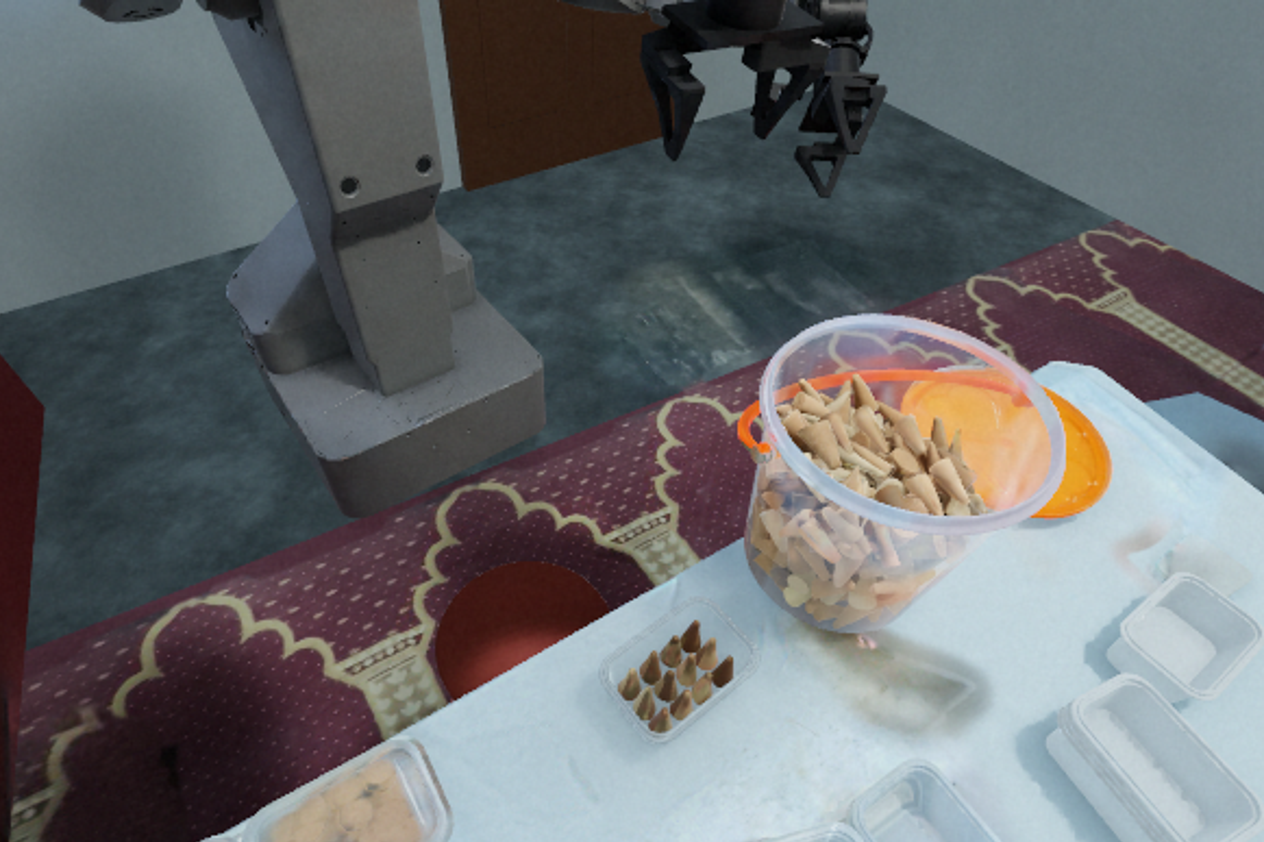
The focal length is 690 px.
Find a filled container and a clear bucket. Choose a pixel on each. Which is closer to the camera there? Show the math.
Filled container: pixel (401, 810), depth ≈ 43.6 cm
Clear bucket: pixel (903, 377), depth ≈ 57.3 cm
Compare the depths: 43.6 < 57.3
Closer: filled container
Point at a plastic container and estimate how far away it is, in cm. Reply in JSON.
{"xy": [1197, 651], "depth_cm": 57.7}
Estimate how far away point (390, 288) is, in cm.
122.4
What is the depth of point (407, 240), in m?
1.183
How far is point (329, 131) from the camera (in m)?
0.934
